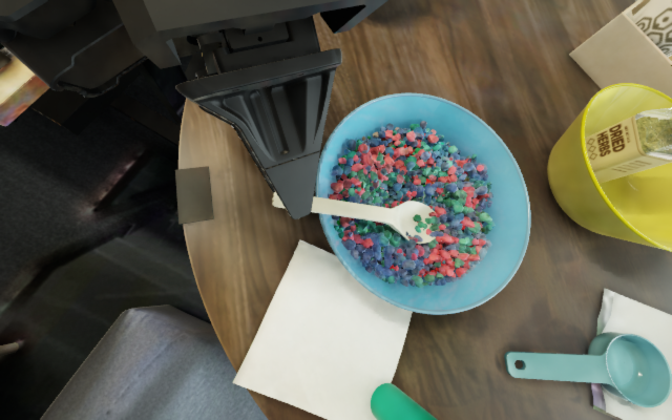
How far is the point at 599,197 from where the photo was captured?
0.238 meters

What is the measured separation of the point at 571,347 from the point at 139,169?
1538 mm

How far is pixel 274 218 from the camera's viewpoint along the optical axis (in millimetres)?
243

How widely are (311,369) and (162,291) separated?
3.886 ft

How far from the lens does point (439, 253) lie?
226mm

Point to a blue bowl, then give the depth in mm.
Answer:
[500, 161], 231 mm

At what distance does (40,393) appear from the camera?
982 millimetres

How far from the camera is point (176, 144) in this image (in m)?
1.157

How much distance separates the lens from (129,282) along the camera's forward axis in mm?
1116

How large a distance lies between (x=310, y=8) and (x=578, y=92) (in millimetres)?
455

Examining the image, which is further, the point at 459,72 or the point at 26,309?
the point at 26,309

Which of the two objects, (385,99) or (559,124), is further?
(559,124)

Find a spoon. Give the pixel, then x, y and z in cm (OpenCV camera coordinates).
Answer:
(403, 219), at (5.8, 0.9, 22.6)

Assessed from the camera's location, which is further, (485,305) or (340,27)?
(485,305)

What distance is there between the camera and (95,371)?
73.6 cm

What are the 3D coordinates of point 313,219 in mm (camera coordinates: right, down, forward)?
(-21, 9, 249)

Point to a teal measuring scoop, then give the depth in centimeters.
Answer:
(622, 357), 26.3 centimeters

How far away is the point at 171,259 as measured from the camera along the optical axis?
116.5cm

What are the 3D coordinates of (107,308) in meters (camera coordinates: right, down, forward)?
(-0.933, 0.401, 1.081)

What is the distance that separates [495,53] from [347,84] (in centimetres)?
21.2
